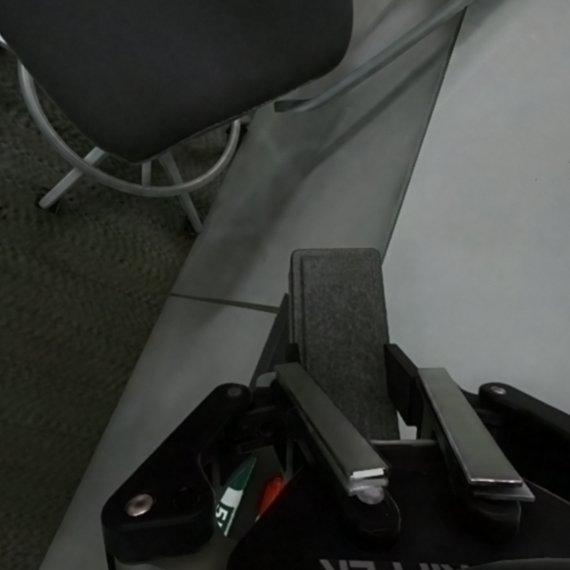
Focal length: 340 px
- nearer of the spot at (x=355, y=298) and the black office chair at (x=117, y=28): the spot at (x=355, y=298)
- the spot at (x=420, y=425) depth estimate: 13 cm
- camera depth of the spot at (x=358, y=336): 17 cm
- range to the spot at (x=560, y=105): 24 cm
- depth to the spot at (x=122, y=386): 104 cm
